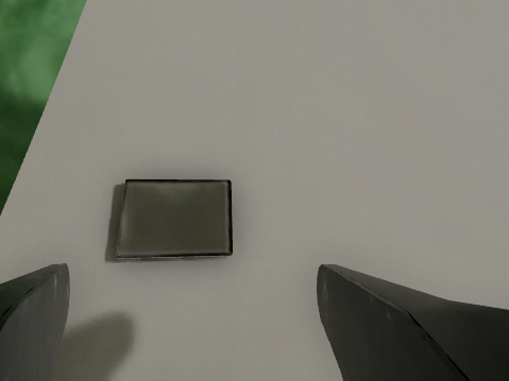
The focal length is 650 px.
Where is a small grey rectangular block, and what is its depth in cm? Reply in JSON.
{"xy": [182, 225], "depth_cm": 12.9}
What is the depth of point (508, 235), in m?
0.133
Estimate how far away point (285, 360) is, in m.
0.126
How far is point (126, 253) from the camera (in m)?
0.128
